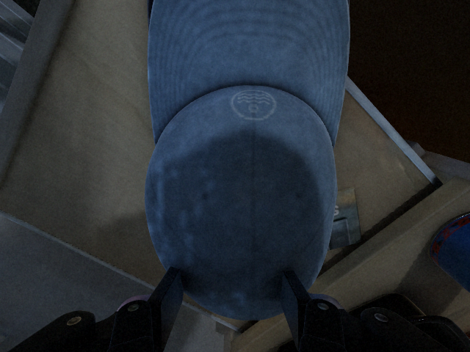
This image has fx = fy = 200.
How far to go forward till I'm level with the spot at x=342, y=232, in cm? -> 11.7cm
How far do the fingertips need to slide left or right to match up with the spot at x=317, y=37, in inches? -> 2.3in to the right
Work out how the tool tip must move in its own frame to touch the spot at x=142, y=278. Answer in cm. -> 12.7cm to the left, 8.0cm down and 15.1cm forward
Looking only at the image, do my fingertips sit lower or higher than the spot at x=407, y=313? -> higher
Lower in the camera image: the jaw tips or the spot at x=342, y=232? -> the jaw tips
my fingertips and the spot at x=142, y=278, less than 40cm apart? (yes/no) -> yes
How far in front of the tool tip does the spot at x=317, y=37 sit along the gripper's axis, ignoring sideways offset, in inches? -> 0.4in
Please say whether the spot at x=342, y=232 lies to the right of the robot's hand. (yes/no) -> yes
